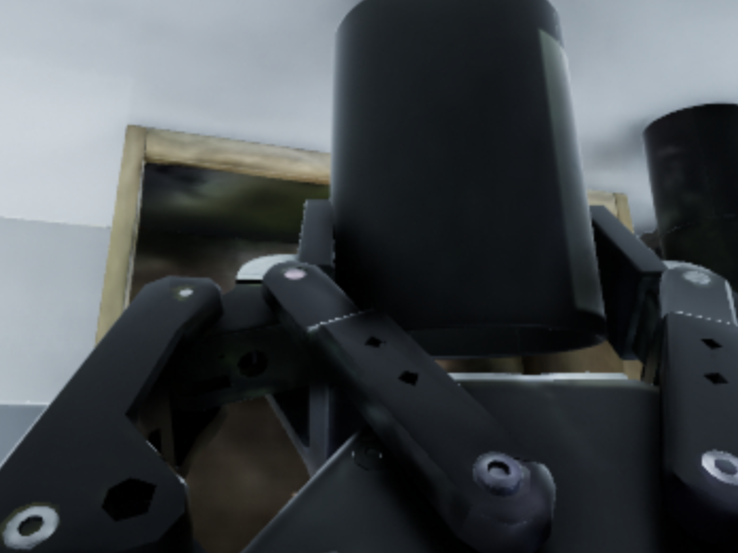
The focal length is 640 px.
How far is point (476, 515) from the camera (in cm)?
6.5
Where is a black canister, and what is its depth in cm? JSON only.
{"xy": [510, 206], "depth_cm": 12.9}
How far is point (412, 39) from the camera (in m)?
0.14
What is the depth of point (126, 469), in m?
0.07
